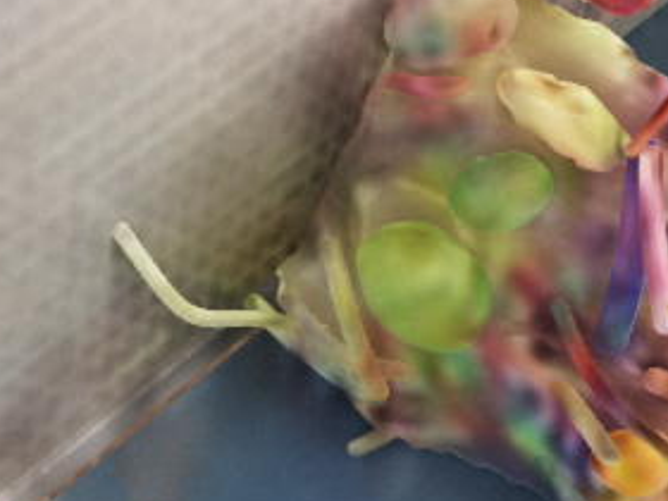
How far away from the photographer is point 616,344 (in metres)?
0.32

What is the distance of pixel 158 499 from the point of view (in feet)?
1.19

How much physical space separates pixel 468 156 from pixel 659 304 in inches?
3.66

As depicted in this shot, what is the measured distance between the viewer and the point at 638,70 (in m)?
0.36

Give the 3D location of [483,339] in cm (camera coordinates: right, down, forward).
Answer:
(5.0, 3.1, 34.6)

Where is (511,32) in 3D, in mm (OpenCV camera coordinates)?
(64, -79, 365)

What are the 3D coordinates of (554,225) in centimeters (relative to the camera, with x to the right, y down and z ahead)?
(7.4, -0.9, 34.4)

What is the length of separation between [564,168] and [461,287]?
0.179 ft

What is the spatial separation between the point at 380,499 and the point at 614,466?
81mm

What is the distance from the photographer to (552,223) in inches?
13.56

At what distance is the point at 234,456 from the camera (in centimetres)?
36.9

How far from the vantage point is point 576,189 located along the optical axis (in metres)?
0.35

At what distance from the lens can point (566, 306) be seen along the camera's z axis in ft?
1.09

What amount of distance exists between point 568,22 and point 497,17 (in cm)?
2.8

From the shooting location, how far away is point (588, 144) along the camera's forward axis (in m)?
0.33

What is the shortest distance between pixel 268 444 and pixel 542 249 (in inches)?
4.85

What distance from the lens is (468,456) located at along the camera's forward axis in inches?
13.84
